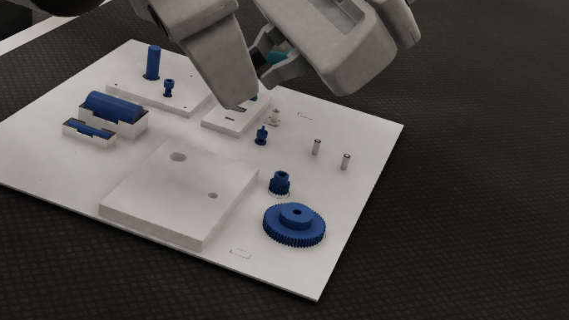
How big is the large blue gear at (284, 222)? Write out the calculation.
Actual size ≈ 6.0 cm
Endpoints: (262, 218), (325, 231)
Size in the image = sqrt((325 - 262)^2 + (231 - 218)^2) = 64 px
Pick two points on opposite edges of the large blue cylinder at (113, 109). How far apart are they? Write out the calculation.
Actual size ≈ 5.9 cm
Endpoints: (85, 100), (138, 118)
Size in the image = sqrt((138 - 85)^2 + (118 - 100)^2) = 56 px
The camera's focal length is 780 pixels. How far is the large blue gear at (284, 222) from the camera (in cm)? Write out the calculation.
Distance = focal length * actual size / size in the image = 780 * 6.0 / 64 = 73.1 cm
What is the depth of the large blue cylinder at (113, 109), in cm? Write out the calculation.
Distance = focal length * actual size / size in the image = 780 * 5.9 / 56 = 82.2 cm
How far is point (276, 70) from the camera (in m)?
0.76
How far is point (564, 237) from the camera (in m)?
0.84
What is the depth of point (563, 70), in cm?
126.2
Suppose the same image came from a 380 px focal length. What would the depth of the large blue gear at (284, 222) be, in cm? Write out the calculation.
Distance = focal length * actual size / size in the image = 380 * 6.0 / 64 = 35.6 cm
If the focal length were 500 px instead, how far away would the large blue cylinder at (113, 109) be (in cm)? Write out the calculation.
Distance = focal length * actual size / size in the image = 500 * 5.9 / 56 = 52.7 cm
